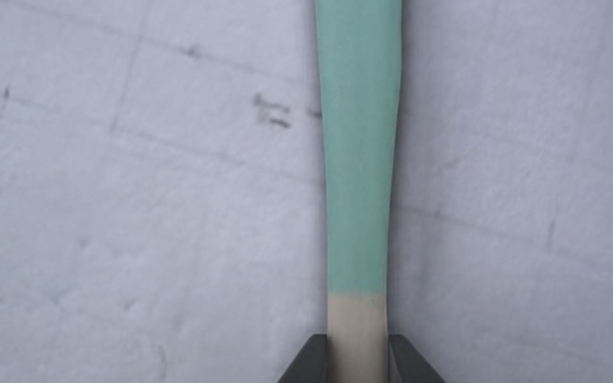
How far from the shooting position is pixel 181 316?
122 millimetres

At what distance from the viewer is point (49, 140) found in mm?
123

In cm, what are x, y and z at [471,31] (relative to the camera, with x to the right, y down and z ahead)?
(3.6, -3.5, 11.7)

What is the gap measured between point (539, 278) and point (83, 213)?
0.321ft

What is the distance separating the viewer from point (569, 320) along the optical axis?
117 mm

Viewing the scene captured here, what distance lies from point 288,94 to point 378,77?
0.077 ft

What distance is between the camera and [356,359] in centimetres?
10.4

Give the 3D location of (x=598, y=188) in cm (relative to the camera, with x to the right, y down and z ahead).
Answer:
(6.3, -0.1, 11.6)

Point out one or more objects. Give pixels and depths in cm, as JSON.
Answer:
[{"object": "green handled beige spatula", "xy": [351, 39], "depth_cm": 10.4}]

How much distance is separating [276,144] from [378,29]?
0.108 ft

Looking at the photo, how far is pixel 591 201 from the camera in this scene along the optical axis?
0.382ft

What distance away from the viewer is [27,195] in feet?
0.41

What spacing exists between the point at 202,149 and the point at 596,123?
85mm

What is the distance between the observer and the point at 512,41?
11.7 centimetres

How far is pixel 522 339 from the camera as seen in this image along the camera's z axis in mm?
118
